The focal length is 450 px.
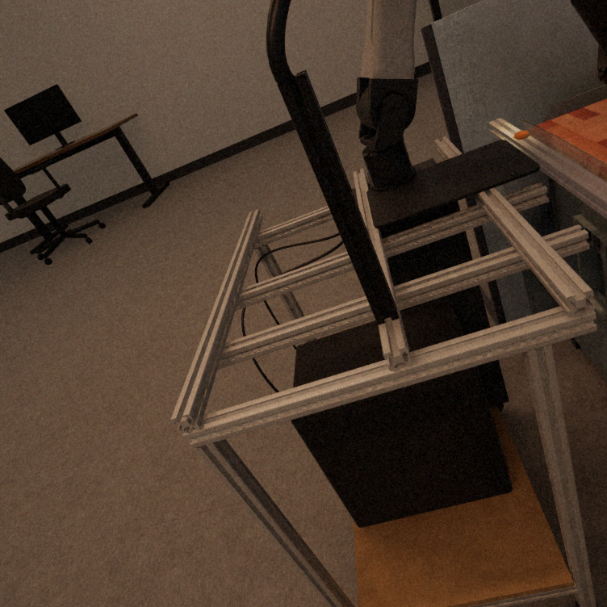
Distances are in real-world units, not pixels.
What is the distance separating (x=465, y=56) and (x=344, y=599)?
3.098 ft

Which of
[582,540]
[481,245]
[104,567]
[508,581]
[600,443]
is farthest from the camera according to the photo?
[104,567]

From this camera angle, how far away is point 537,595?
565mm

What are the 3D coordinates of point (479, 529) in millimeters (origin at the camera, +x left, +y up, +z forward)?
(-256, -325, 643)

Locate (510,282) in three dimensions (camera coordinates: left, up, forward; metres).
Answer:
(-0.511, 0.051, 1.081)

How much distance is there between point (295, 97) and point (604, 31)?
1.857 ft

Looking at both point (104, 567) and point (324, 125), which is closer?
point (324, 125)

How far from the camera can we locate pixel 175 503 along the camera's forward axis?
1179 mm

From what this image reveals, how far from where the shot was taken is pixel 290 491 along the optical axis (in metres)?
1.05

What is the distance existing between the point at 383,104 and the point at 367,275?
0.980ft

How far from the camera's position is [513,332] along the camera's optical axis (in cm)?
35.0

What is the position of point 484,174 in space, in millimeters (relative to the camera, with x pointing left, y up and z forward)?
(-223, 158, 540)

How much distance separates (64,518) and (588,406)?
1.37 m

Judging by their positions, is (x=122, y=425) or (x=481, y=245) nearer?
(x=481, y=245)

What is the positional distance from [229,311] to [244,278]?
85 mm

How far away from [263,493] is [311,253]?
5.311ft

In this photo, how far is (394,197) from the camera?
597 millimetres

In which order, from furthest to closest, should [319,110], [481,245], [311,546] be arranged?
[481,245]
[311,546]
[319,110]

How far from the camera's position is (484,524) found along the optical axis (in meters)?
0.65

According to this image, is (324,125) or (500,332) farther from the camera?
(500,332)

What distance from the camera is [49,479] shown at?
1492mm

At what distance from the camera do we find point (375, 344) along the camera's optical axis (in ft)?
2.10

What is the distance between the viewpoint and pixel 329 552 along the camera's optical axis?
0.90 m
